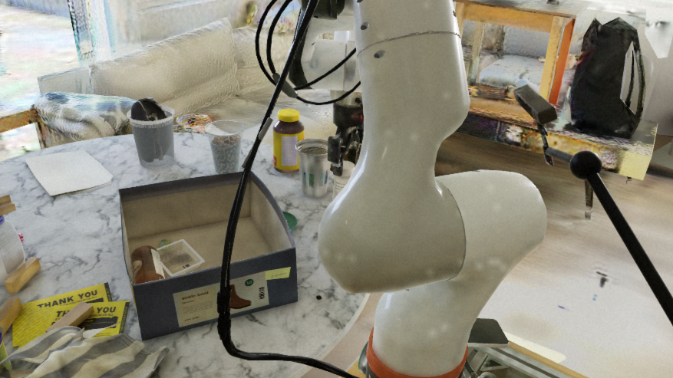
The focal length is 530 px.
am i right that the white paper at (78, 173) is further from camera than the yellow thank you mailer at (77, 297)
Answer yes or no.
yes
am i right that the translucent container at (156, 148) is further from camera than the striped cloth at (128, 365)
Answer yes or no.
yes
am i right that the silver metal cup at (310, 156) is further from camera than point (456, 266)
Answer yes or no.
yes
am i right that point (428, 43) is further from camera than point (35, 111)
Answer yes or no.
no
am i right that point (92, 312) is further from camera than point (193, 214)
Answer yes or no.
no
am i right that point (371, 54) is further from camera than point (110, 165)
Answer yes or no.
no
